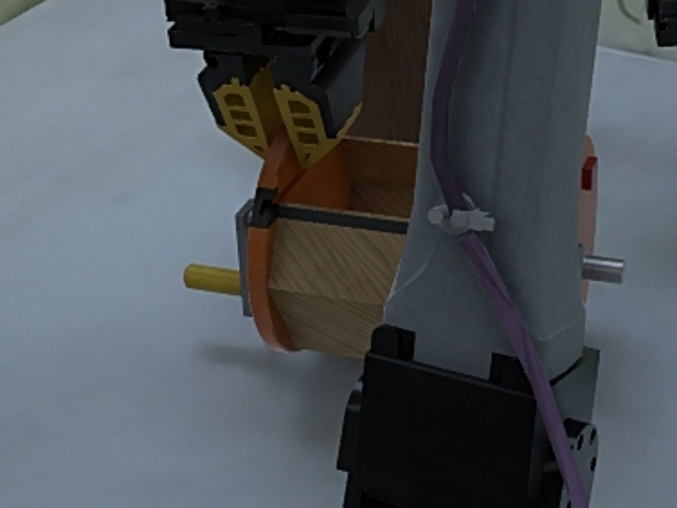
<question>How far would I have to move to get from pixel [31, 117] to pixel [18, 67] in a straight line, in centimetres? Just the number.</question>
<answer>8.9</answer>
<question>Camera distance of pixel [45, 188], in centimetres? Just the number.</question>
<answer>101.0</answer>
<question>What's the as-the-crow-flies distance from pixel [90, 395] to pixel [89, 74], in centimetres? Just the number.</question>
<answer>39.0</answer>
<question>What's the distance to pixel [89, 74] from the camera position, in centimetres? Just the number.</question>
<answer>114.4</answer>
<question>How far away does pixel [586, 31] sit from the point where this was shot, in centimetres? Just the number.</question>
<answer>51.4</answer>
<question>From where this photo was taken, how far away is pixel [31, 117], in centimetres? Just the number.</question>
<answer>109.6</answer>
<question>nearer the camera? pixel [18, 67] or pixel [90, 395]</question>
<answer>pixel [90, 395]</answer>
